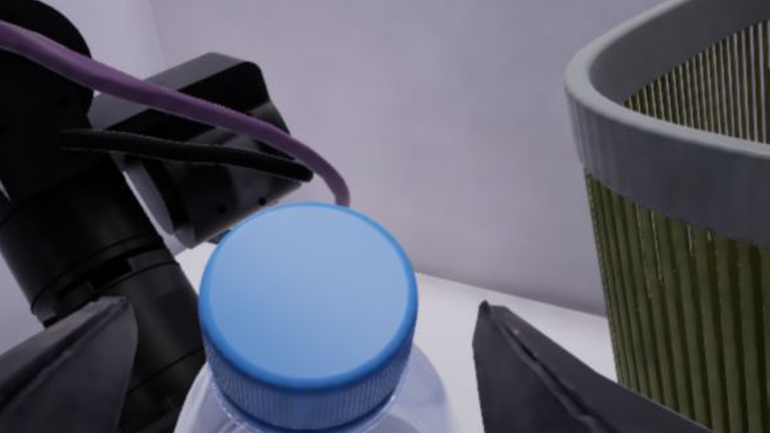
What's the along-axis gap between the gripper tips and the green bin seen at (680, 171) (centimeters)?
5.4 cm
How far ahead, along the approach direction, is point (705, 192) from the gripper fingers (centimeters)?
4.8 cm
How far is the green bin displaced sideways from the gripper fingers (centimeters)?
Right 9.0 cm
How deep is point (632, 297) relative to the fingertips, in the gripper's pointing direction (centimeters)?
5.7 cm
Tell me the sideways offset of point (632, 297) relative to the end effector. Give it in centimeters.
Right 9.3 cm
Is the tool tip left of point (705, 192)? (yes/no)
Yes
